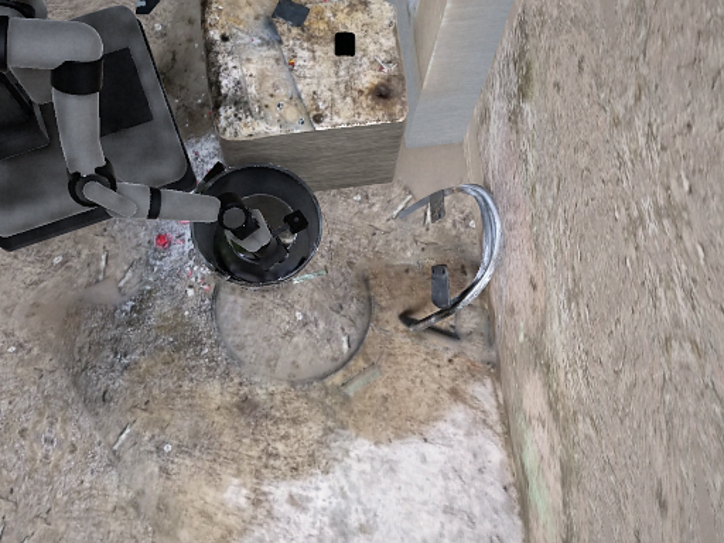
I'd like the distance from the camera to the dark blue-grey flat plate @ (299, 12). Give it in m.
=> Roughly 1.90 meters
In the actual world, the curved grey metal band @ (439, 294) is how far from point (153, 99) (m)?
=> Roughly 0.81 meters
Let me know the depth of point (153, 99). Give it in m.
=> Roughly 2.04 meters
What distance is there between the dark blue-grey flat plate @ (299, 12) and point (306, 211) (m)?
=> Roughly 0.45 meters
